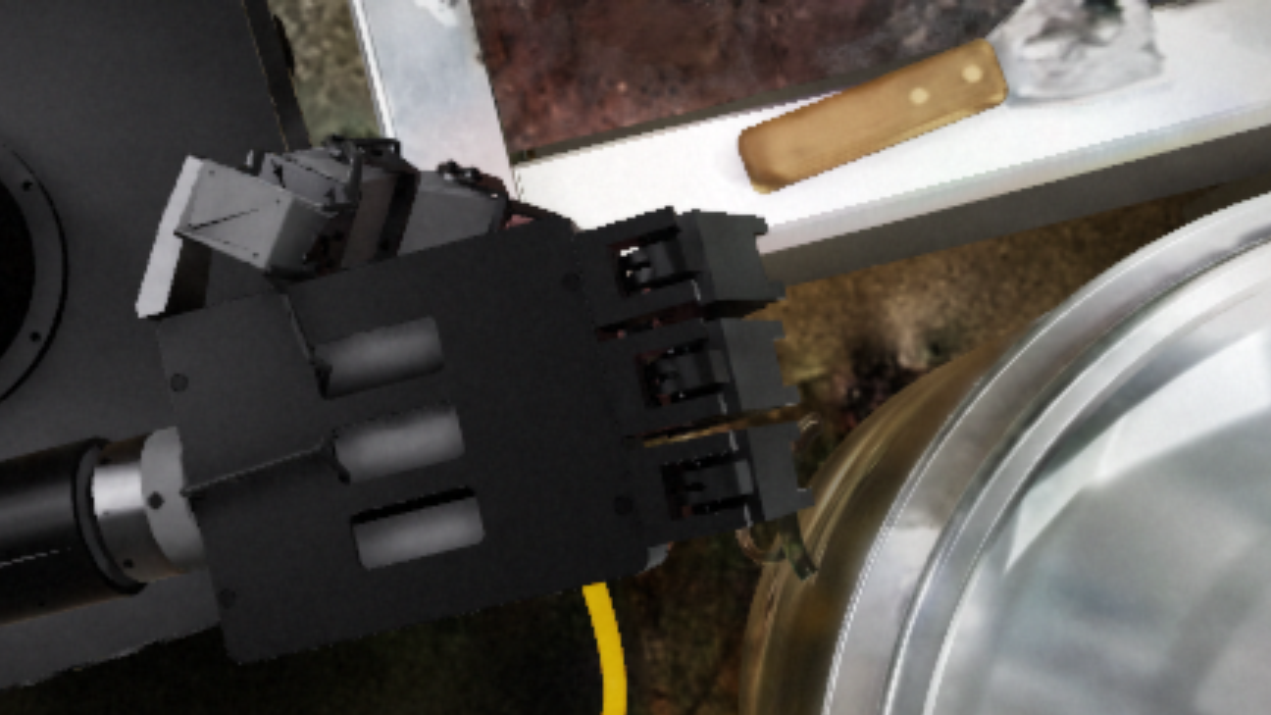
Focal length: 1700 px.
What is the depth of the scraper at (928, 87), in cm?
72.3
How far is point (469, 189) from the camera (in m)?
0.589
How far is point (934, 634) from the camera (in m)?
0.693
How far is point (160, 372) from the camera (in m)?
1.063
